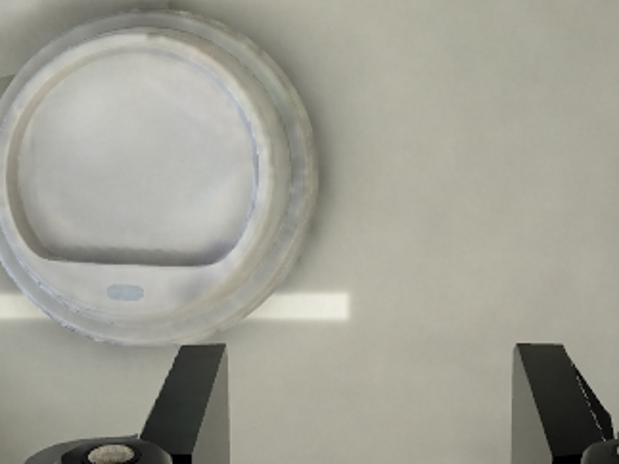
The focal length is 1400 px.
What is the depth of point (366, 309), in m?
0.37
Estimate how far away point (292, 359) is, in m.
0.37
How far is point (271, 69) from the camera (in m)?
0.37
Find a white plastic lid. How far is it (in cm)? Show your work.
Location: (83, 173)
Edges: (149, 7), (149, 348)
Size in pixels = 348 - 7 = 341 px
Actual size ≈ 9.0 cm
Depth = focal length * actual size / size in pixels = 1400 * 9.0 / 341 = 37.0 cm
